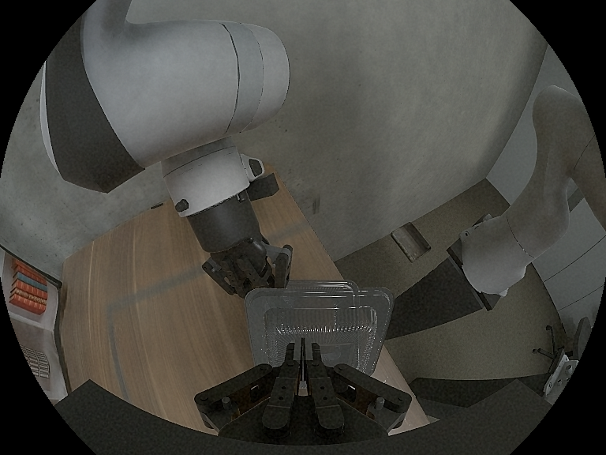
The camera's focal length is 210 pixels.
the point at (261, 141) distance from viewpoint: 0.467 meters
farther target (the point at (81, 280), the point at (391, 419)): the point at (81, 280)
farther of the point at (151, 118) and the point at (317, 166): the point at (317, 166)
